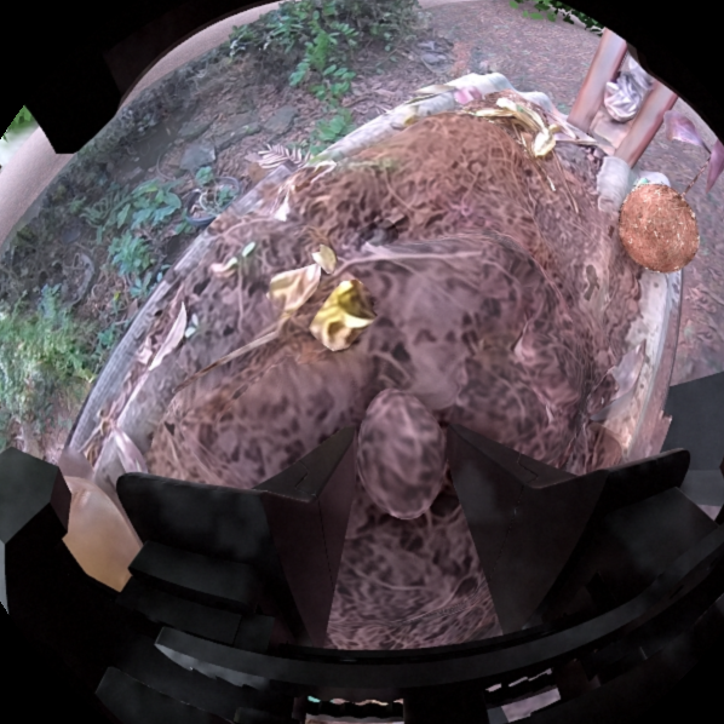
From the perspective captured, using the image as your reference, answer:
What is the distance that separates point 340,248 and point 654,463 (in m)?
0.188

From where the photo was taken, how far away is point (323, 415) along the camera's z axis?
113mm

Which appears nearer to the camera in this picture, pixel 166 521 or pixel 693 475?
pixel 166 521

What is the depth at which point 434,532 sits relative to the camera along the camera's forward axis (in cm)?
9.7

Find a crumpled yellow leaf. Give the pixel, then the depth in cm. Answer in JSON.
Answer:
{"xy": [345, 305], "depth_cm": 14.9}

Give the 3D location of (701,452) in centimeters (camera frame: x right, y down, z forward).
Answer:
(40.6, 10.4, 18.0)

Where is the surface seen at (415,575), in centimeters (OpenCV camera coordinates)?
(1.9, 7.8, 9.0)

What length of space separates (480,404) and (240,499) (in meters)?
0.096

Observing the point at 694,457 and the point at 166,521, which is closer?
the point at 166,521

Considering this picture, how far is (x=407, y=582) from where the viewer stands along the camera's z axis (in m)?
0.089

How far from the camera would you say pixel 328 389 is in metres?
0.120

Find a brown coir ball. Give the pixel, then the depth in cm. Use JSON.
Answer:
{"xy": [664, 227], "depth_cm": 13.1}

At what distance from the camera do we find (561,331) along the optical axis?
125 mm

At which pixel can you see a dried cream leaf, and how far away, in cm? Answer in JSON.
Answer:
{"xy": [283, 293], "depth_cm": 17.3}

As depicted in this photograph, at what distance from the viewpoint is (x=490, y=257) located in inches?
4.76

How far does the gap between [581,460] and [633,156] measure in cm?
40.1

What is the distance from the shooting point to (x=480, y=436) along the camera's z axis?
0.087 meters

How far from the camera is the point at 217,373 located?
0.157m

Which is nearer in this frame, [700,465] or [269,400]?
[269,400]

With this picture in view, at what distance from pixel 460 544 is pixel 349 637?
0.081 m
